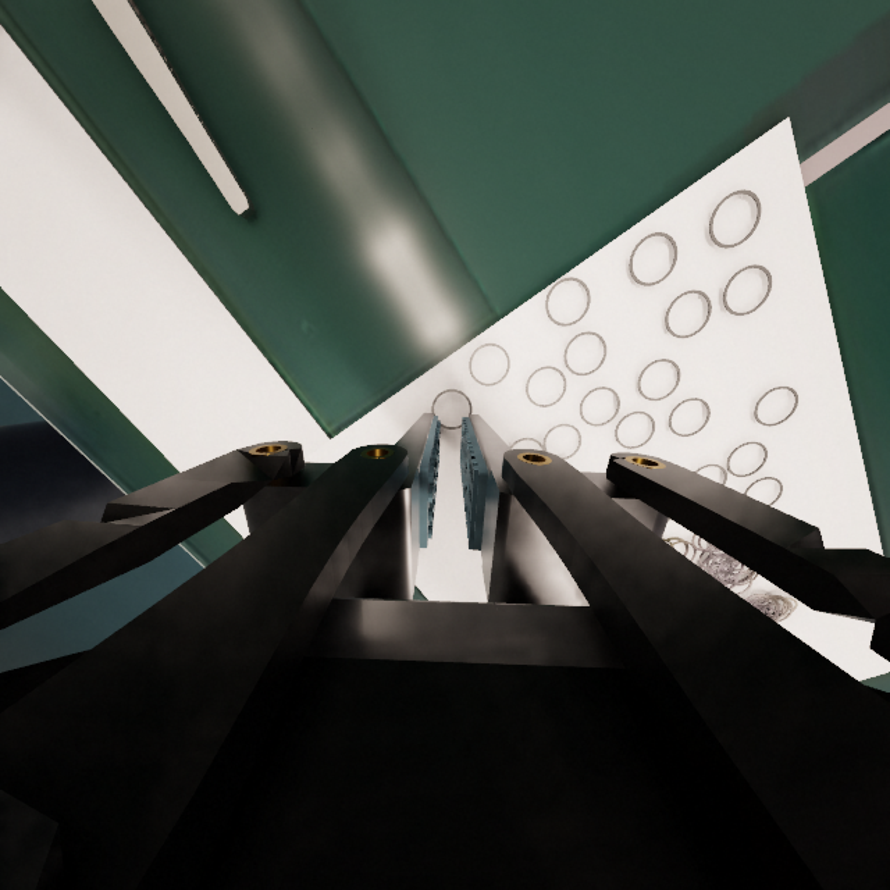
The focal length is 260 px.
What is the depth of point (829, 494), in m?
0.13
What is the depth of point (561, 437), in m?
0.12
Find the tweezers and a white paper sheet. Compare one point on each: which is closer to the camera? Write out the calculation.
Tweezers: pixel (136, 25), depth ~ 8.2 cm
White paper sheet: pixel (830, 452), depth ~ 12.3 cm
Comparison: 8.2 < 12.3
Closer: tweezers
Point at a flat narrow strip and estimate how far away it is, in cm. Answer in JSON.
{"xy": [855, 143], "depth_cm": 9.2}
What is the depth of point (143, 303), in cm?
11.0
